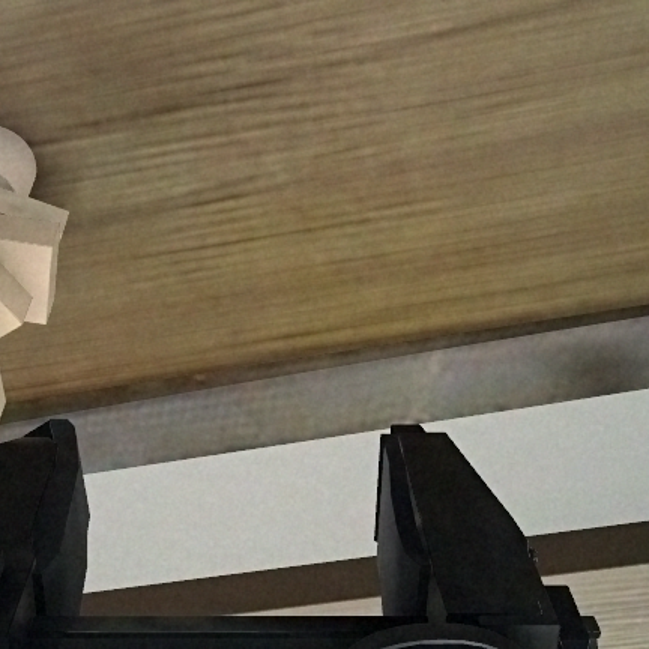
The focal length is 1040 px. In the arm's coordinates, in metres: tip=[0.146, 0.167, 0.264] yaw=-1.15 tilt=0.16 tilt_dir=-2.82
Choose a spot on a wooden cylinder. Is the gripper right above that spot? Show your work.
Wooden cylinder: pixel (5, 159)
Where the gripper would land: (247, 60)
Gap right in the picture ≈ -0.079 m
Gap up in the picture ≈ -0.026 m
Picture right, in the arm's axes = (cos(yaw), sin(yaw)) = (cos(-1.15), sin(-1.15)) = (0.408, -0.913)
Picture up, in the arm's axes = (-sin(yaw), cos(yaw)) = (0.913, 0.408)
Move = gap right * picture right + gap up * picture up = -0.079 * (0.408, -0.913) + (-0.026) * (0.913, 0.408) = (-0.056, 0.062) m
Goal = tip + move = (0.146, 0.167) + (-0.056, 0.062) = (0.090, 0.229) m
Distance to move = sqrt((-0.056)^2 + 0.062^2) = 0.084 m
Lined up (within 0.02 m)? 0.084 >= 0.02, so no
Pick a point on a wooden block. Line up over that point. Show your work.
Wooden block: pixel (36, 263)
Where the gripper would land: (247, 60)
Gap right in the picture ≈ -0.063 m
Gap up in the picture ≈ -0.041 m
Picture right, in the arm's axes = (cos(yaw), sin(yaw)) = (cos(-1.15), sin(-1.15)) = (0.408, -0.913)
Picture up, in the arm's axes = (-sin(yaw), cos(yaw)) = (0.913, 0.408)
Move = gap right * picture right + gap up * picture up = -0.063 * (0.408, -0.913) + (-0.041) * (0.913, 0.408) = (-0.063, 0.041) m
Goal = tip + move = (0.146, 0.167) + (-0.063, 0.041) = (0.083, 0.208) m
Distance to move = sqrt((-0.063)^2 + 0.041^2) = 0.075 m
Lined up already (within 0.02 m)? 0.075 >= 0.02, so no
